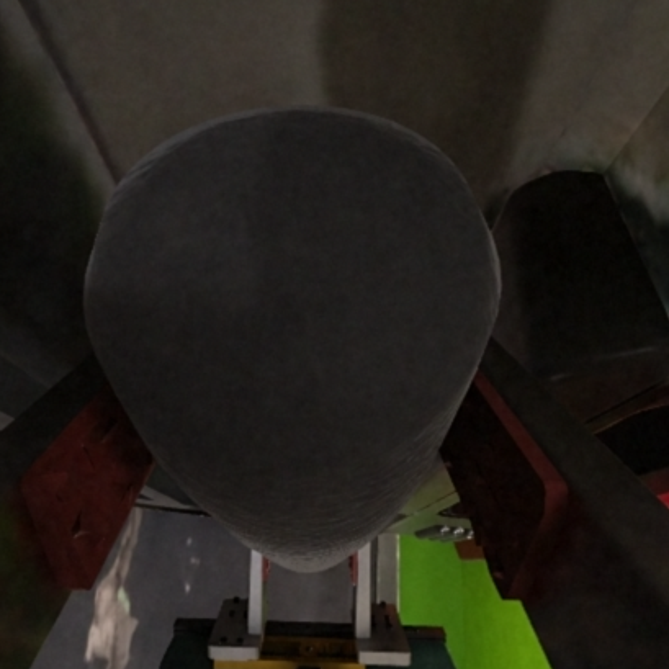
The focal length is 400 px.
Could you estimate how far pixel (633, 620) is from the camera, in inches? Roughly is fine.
That's 1 in.
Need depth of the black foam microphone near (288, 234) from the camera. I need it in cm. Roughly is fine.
Roughly 3 cm from the viewpoint.
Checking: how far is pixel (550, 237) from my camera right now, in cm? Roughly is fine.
Around 7 cm.
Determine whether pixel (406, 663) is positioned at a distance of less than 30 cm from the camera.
yep
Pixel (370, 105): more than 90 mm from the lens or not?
nope
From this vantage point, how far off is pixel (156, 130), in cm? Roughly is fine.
7 cm or so.
